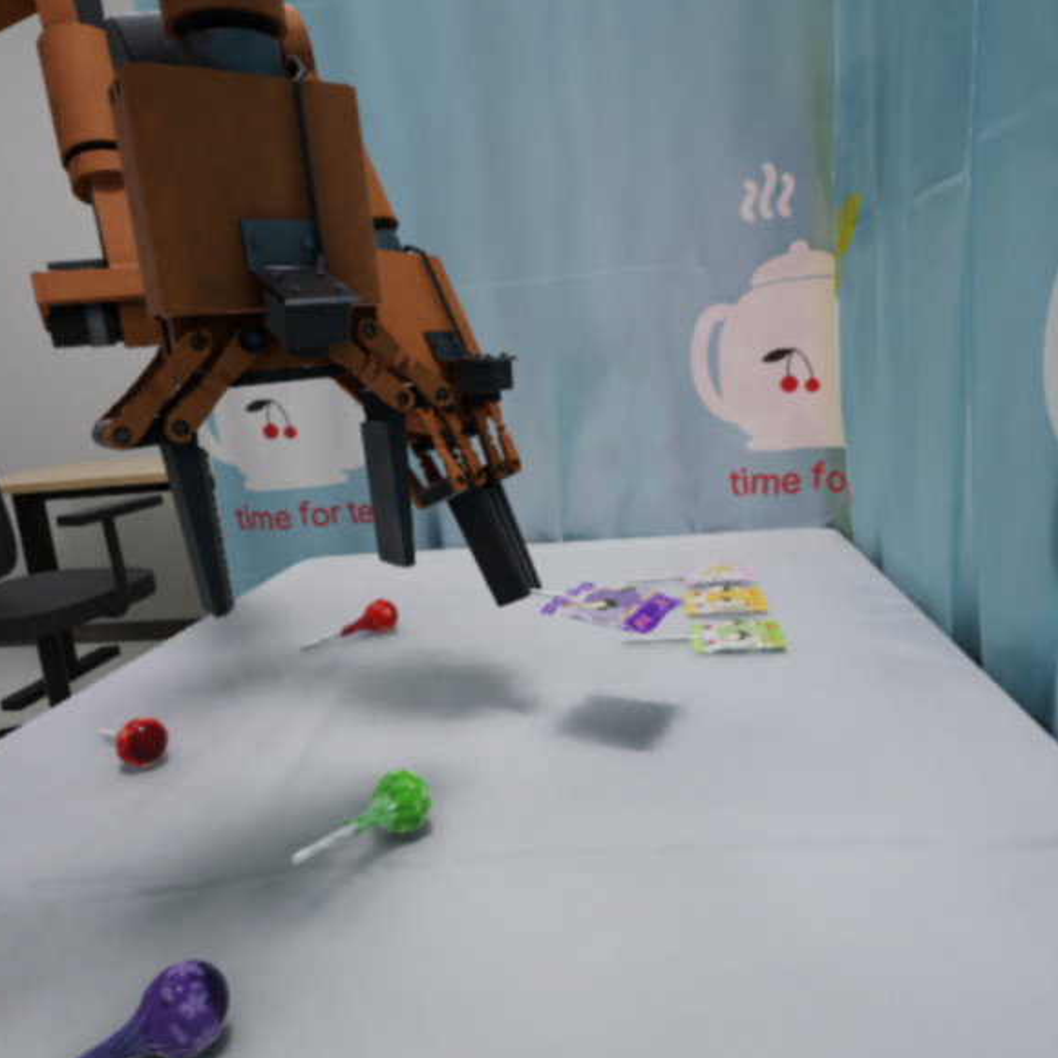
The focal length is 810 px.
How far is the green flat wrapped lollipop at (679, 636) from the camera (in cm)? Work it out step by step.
Real size ≈ 10.9 cm
Edge pixels: (621, 639), (781, 633)
Size in pixels = √((781 - 621)² + (639 - 633)²) = 160 px
Distance from the camera = focal length · real size / size in pixels = 810 · 10.9 / 160 = 55.2 cm
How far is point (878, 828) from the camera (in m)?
0.330
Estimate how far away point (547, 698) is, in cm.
48.8
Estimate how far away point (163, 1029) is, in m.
0.239
